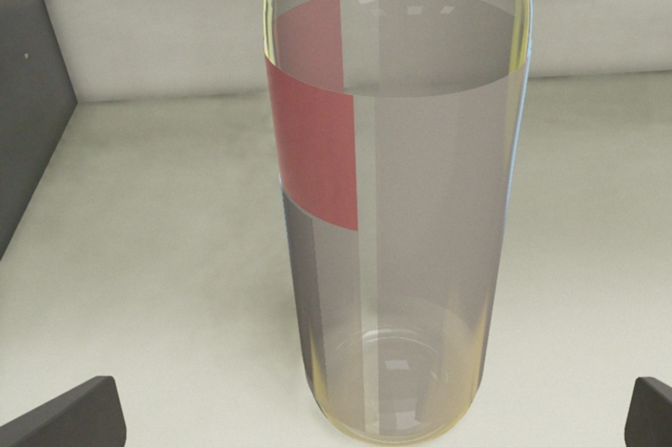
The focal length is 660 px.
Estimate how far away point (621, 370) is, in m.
0.22
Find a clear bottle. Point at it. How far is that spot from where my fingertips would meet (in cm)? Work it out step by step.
Where the fingertips would meet: at (375, 404), depth ≈ 11.6 cm
Clear bottle: at (434, 86), depth ≈ 11.6 cm
Ahead = object depth - fingertip depth = 11.6 - 11.6 = 0.0 cm
Right of the fingertips ≈ 1.0 cm
Down from the fingertips ≈ -5.6 cm
Straight-line distance = sqrt(ahead^2 + right^2 + down^2) = sqrt(0.0^2 + 1.0^2 + (-5.6)^2) = 5.7 cm
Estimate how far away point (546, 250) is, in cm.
26.4
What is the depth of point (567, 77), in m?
0.38
